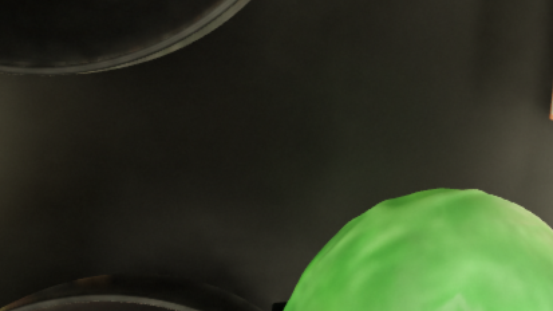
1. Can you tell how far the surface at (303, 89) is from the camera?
around 24.9 centimetres
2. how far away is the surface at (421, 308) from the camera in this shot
around 11.0 centimetres
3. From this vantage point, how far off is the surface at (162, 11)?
around 23.1 centimetres
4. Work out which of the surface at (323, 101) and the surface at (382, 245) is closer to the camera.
the surface at (382, 245)
